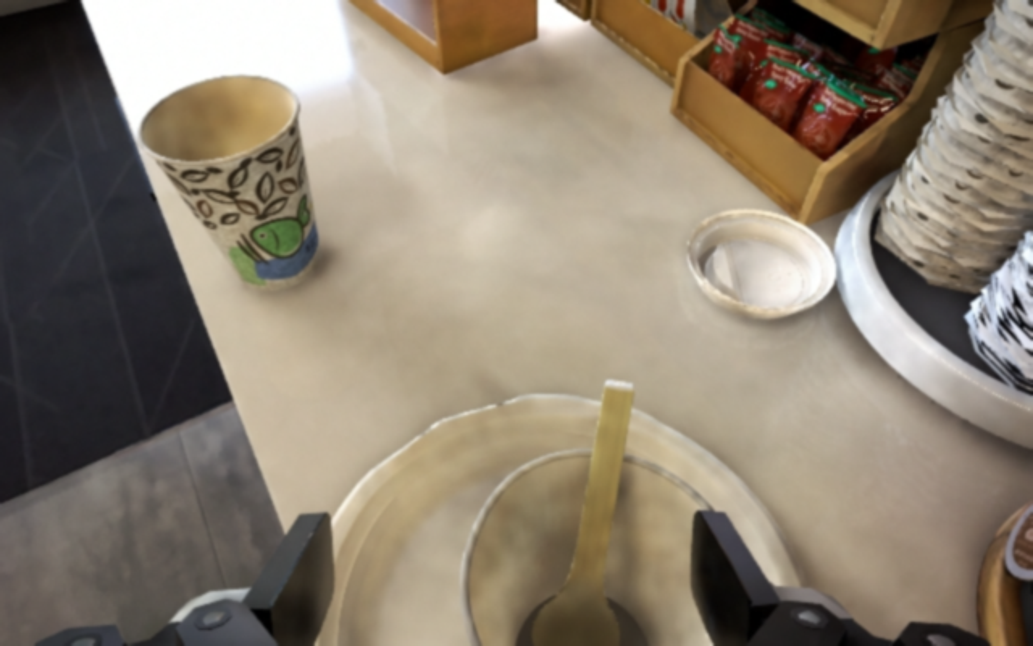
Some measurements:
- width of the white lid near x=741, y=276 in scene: 3.6 inches
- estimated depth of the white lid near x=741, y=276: 17.2 inches
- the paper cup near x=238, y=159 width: 3.1 inches
